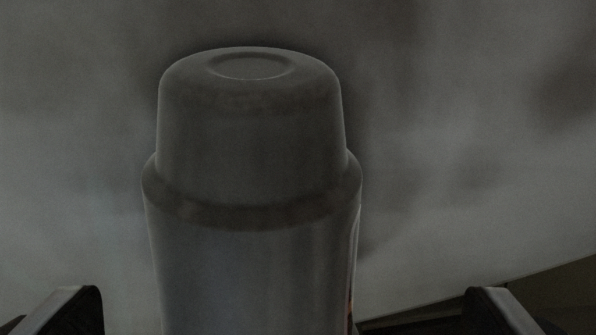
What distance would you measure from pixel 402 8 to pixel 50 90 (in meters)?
0.072

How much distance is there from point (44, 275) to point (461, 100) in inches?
4.51

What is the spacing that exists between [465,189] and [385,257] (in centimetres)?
2.8

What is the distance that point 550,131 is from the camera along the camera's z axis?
4.30 inches

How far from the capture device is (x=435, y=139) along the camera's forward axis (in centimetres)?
11.0

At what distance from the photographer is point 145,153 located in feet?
0.363

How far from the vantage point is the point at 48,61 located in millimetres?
98

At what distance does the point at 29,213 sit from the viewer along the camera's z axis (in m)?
0.120

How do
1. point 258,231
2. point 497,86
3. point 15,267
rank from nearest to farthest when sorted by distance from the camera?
point 258,231
point 497,86
point 15,267

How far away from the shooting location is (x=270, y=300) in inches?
3.17

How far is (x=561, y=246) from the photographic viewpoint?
5.10 inches

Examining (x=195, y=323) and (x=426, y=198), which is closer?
(x=195, y=323)

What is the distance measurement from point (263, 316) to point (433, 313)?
1280 mm

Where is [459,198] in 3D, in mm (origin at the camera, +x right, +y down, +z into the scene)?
(39, 8, 120)

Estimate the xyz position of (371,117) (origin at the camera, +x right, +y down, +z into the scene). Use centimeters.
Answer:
(1.6, -1.1, 10.6)

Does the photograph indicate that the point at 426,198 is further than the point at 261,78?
Yes

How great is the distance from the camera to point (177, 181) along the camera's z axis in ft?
0.252

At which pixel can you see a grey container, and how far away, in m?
(238, 196), 0.074 m
